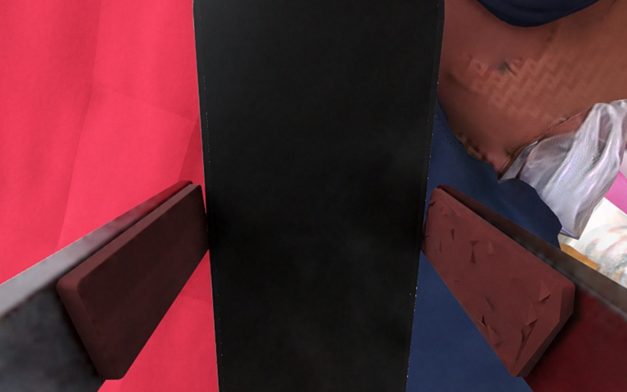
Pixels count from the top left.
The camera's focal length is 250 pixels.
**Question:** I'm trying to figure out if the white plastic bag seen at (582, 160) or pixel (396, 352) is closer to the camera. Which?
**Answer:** Pixel (396, 352)

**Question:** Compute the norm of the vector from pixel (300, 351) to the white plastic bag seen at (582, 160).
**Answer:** 12.4 inches

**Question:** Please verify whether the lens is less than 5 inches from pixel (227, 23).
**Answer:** Yes

